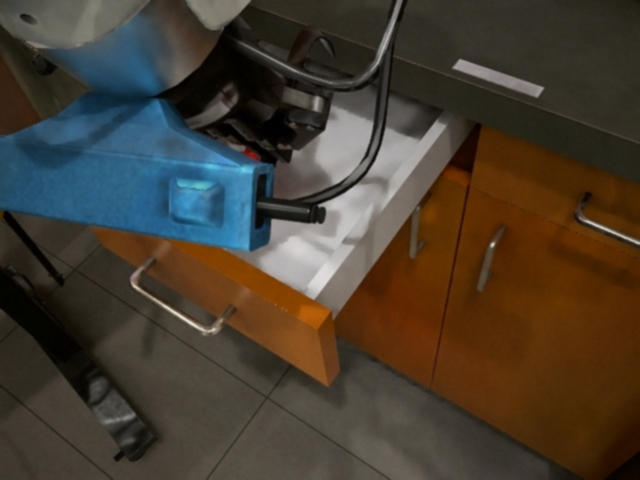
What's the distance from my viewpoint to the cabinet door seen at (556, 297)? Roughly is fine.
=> 69 centimetres
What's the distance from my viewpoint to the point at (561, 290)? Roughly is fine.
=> 67 centimetres
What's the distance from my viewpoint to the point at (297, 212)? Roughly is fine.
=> 24 centimetres
